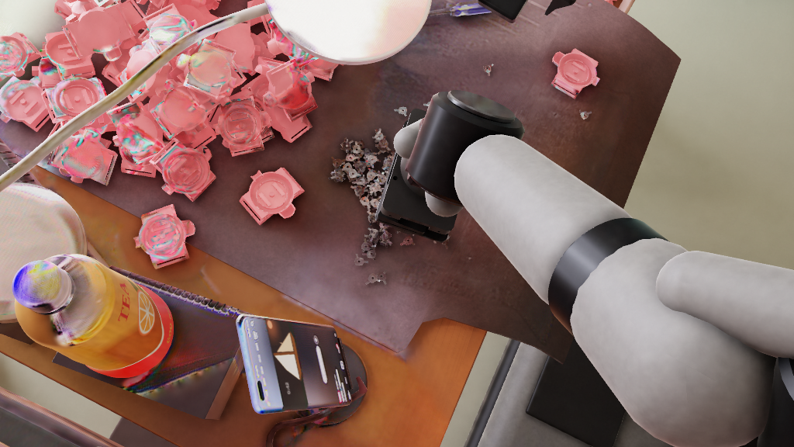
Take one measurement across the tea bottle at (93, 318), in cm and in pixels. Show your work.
Physical size: about 6.9 cm
Endpoints: (73, 359), (117, 272)
Apparent size = sqrt((117 - 73)^2 + (359 - 272)^2) = 97 px
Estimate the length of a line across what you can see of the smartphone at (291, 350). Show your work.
Physical size: about 7.3 cm
Endpoints: (285, 319), (303, 409)
Apparent size = sqrt((303 - 285)^2 + (409 - 319)^2) = 92 px
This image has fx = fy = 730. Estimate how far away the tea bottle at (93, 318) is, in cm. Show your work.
Depth = focal length * physical size / apparent size = 730 * 6.9 / 97 = 51.9 cm
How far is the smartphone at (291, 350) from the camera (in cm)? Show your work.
Depth = focal length * physical size / apparent size = 730 * 7.3 / 92 = 57.9 cm
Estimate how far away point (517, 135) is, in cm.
45.5
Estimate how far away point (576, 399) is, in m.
1.17
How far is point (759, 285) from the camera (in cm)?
26.7
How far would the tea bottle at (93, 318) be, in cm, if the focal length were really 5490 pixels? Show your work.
Depth = focal length * physical size / apparent size = 5490 * 6.9 / 97 = 390.5 cm
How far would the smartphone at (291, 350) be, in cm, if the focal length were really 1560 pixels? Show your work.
Depth = focal length * physical size / apparent size = 1560 * 7.3 / 92 = 123.8 cm
